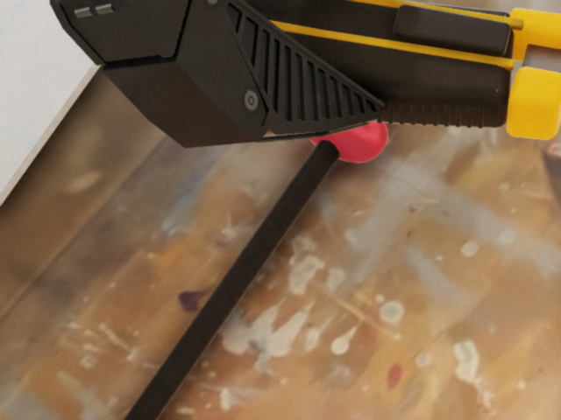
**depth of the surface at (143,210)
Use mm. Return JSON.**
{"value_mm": 648}

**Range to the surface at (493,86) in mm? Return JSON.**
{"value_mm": 577}

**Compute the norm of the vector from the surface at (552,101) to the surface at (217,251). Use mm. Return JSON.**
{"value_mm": 118}

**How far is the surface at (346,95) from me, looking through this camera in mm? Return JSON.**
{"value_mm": 566}

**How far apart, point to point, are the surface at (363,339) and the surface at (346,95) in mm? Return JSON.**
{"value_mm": 88}

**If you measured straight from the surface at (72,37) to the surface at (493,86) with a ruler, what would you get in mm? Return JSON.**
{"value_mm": 117}

